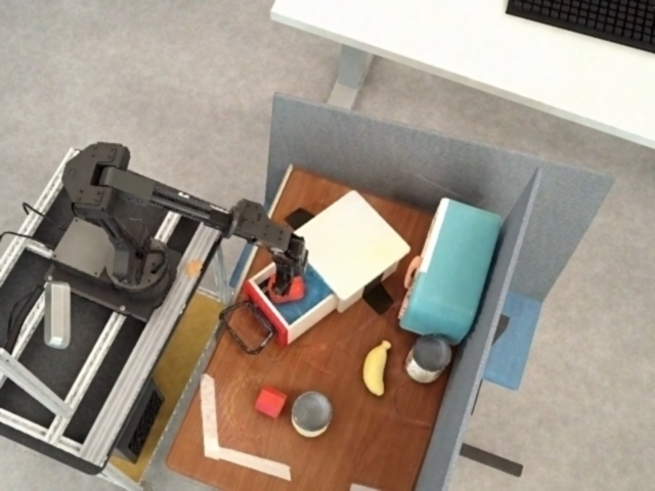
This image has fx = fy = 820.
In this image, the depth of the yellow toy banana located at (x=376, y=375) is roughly 4.6 ft.
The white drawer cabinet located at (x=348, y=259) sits 4.6 ft from the camera.
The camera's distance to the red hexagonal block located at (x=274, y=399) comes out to 4.5 ft.
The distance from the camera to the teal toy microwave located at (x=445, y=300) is 4.4 ft.
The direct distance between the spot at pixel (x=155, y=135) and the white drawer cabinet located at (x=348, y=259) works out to 3.7 ft.
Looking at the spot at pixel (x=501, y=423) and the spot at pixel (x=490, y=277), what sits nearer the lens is the spot at pixel (x=490, y=277).
